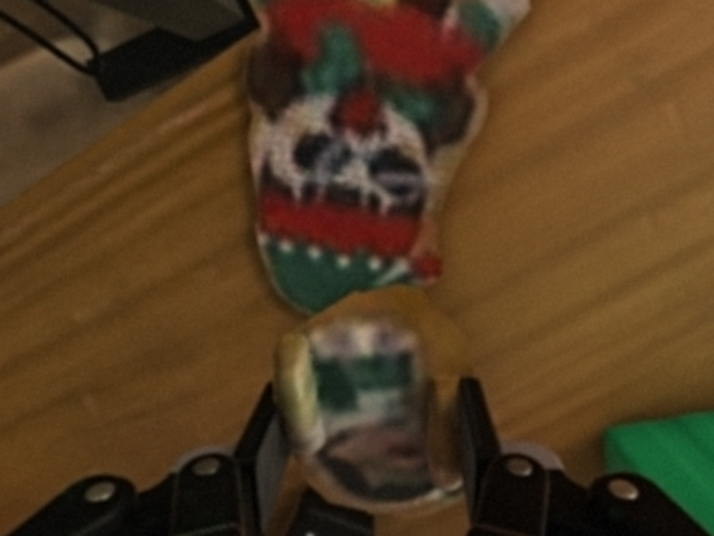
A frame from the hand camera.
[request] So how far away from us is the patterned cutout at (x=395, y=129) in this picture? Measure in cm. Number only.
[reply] 16.9
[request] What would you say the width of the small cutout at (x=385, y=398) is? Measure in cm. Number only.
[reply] 4.9
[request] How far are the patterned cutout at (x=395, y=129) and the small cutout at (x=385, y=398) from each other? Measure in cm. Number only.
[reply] 8.5
